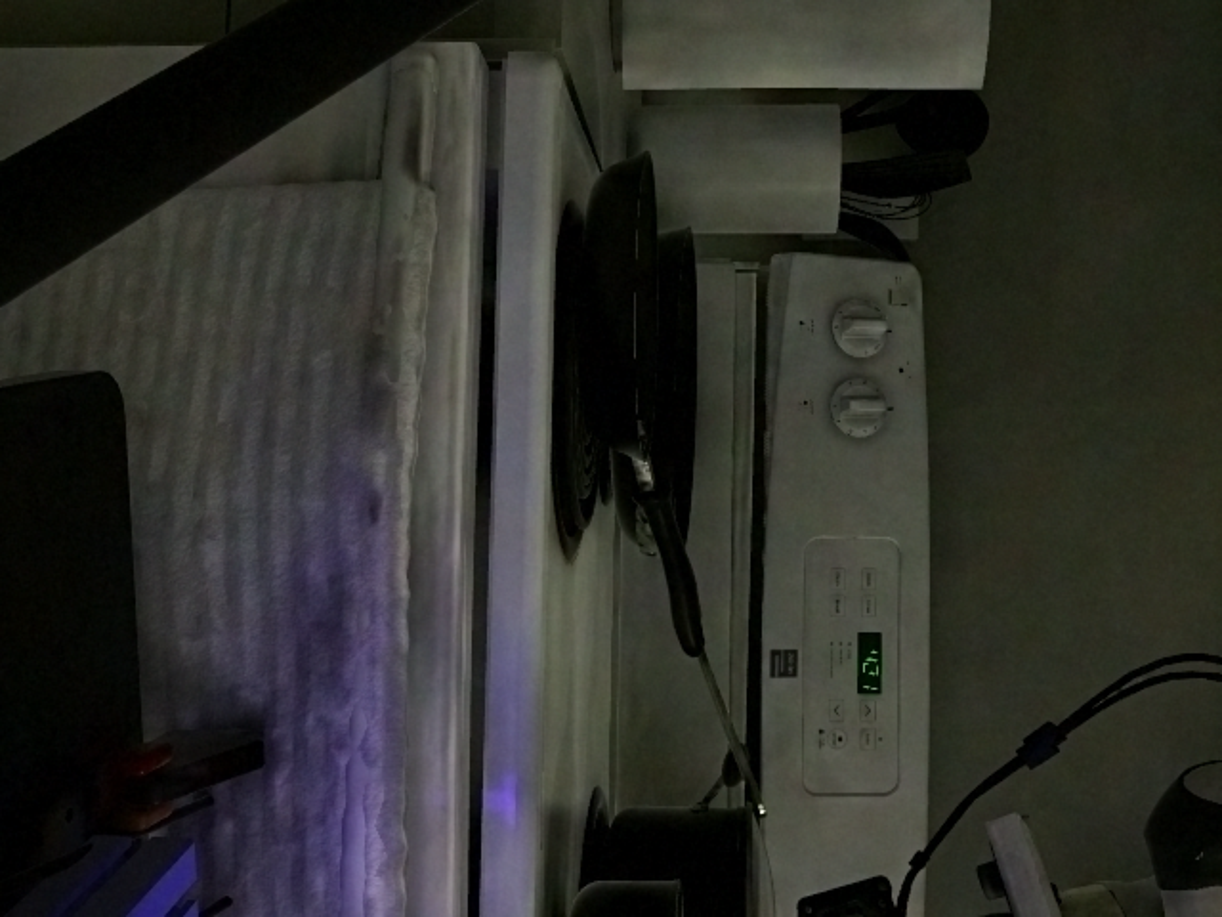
**Question:** Would you mind estimating how wide the stove knob at (x=869, y=335) is?
**Answer:** 5.0 centimeters

**Question:** What depth does the camera see the stove knob at (x=869, y=335) at?
**Answer:** 130.2 centimeters

**Question:** If I drew a straight line from the stove knob at (x=869, y=335) to the black frying pan at (x=627, y=419), how long would it be?
**Answer:** 49.4 centimeters

